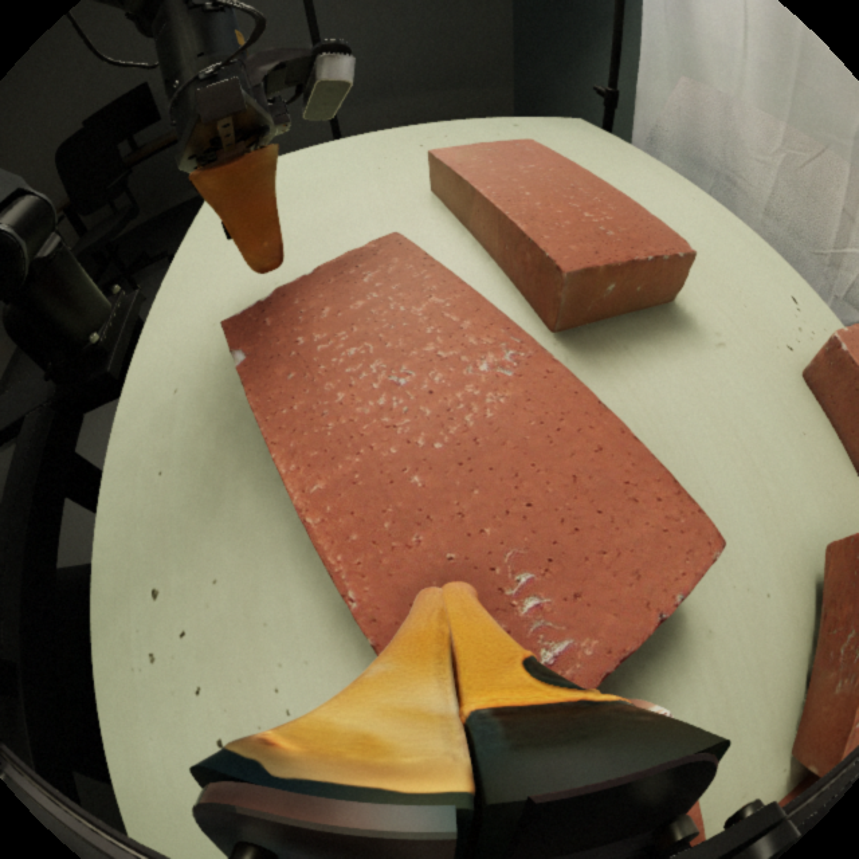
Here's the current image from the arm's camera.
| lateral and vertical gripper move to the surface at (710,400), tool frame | 17.2 cm right, 5.5 cm up. |
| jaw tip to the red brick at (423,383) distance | 9.1 cm. |
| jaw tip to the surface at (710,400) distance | 21.1 cm. |
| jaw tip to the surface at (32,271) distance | 35.5 cm. |
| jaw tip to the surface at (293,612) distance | 10.1 cm. |
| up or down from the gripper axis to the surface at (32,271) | Up. |
